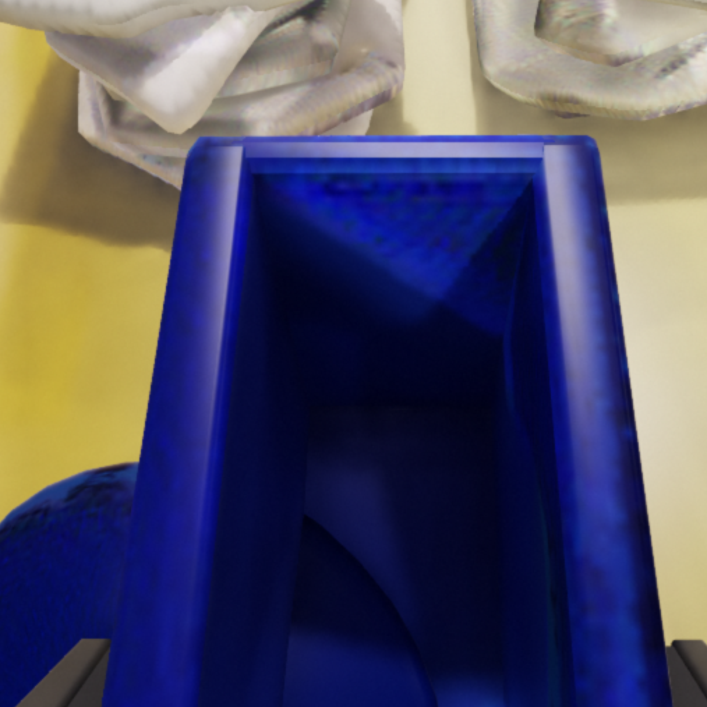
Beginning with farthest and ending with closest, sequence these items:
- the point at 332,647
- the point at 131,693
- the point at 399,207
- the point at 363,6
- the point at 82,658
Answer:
the point at 363,6, the point at 332,647, the point at 399,207, the point at 82,658, the point at 131,693

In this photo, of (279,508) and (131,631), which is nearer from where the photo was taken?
(131,631)

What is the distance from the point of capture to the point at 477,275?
6.23 inches

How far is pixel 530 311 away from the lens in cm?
13.6

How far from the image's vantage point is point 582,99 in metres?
0.351

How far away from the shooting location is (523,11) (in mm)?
376

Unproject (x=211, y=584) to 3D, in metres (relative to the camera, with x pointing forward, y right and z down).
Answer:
(0.106, -0.017, 0.028)

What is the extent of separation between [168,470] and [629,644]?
6.0cm

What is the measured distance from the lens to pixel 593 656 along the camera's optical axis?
96mm

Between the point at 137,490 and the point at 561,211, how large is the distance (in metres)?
0.072

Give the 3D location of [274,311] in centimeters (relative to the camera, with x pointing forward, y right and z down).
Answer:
(15.6, -1.4, -0.7)

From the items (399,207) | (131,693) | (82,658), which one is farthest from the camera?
(399,207)

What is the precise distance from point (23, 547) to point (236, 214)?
103 mm

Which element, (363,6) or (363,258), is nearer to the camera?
(363,258)

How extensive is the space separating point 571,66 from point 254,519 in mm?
281

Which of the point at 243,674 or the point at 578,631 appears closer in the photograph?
the point at 578,631

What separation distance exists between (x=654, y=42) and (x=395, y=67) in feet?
0.342

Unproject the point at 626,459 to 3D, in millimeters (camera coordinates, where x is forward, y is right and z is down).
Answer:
(108, 35, 14)

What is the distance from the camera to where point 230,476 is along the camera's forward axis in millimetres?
118

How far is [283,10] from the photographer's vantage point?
367 millimetres

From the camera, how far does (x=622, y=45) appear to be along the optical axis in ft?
1.075

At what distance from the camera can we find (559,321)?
0.119 metres

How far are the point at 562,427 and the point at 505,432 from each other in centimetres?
6.1
